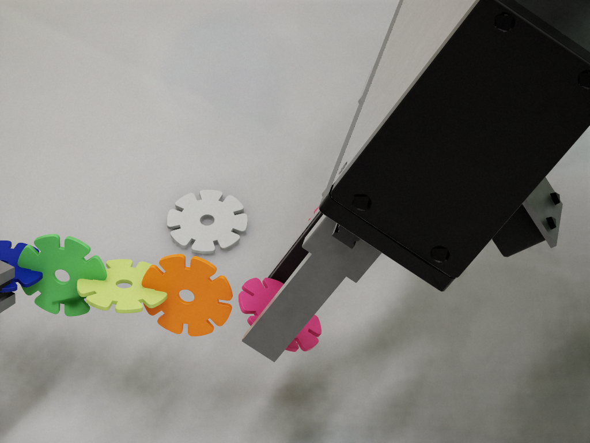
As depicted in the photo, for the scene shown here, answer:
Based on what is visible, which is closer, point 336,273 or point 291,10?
point 336,273

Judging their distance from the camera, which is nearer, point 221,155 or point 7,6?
point 221,155

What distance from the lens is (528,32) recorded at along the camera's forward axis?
0.45 metres

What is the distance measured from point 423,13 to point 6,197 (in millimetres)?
246

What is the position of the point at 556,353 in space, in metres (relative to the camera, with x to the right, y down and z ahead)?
(0.100, 0.051, 0.663)

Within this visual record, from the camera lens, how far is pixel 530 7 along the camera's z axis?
453mm

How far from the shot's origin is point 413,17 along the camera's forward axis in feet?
1.80

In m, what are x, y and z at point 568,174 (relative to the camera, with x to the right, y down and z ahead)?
(0.114, -0.020, 0.723)

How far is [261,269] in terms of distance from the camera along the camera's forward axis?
2.260 feet

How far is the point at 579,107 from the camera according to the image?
455 millimetres

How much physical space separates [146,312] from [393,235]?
20.9 centimetres

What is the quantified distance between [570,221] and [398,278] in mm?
77

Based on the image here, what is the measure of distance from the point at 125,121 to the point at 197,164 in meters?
0.04

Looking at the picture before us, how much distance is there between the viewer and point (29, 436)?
0.64 m

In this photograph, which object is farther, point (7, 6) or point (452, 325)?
point (7, 6)

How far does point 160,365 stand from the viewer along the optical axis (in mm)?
659

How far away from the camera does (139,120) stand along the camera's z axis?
741 millimetres

